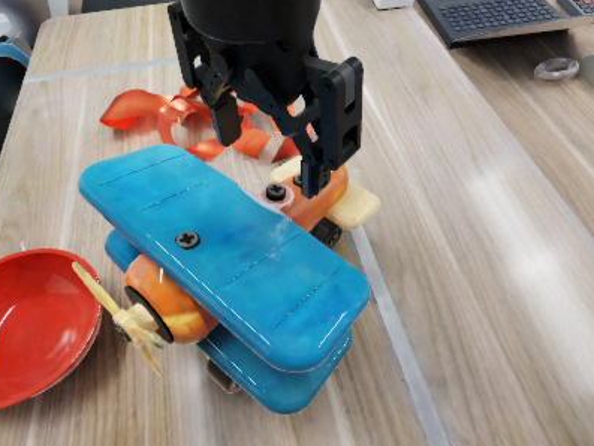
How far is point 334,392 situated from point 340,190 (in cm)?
19.5

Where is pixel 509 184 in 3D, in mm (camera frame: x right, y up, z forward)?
(276, 44, 481)

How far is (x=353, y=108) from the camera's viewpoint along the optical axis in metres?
0.21

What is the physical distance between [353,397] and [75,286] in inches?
12.57

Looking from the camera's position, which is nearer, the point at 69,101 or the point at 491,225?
the point at 491,225

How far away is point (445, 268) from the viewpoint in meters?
0.41

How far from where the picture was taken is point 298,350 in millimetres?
202

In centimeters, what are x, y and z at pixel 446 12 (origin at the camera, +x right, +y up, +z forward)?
(30.1, 41.4, 78.9)

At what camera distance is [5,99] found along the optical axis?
1.42 metres

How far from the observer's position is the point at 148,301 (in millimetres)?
240

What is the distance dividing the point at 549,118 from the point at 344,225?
48.1 centimetres

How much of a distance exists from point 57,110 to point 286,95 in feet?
1.80

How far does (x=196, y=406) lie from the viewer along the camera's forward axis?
32.4 centimetres

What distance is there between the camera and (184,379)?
13.36 inches

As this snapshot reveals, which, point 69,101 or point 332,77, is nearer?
point 332,77

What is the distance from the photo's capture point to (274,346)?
0.20 metres

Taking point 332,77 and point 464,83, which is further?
point 464,83

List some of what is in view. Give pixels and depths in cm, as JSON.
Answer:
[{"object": "black laptop", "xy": [481, 24], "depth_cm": 75.7}, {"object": "toy airplane", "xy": [186, 250], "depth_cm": 24.8}, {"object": "red ribbon", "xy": [183, 105], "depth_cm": 57.8}]
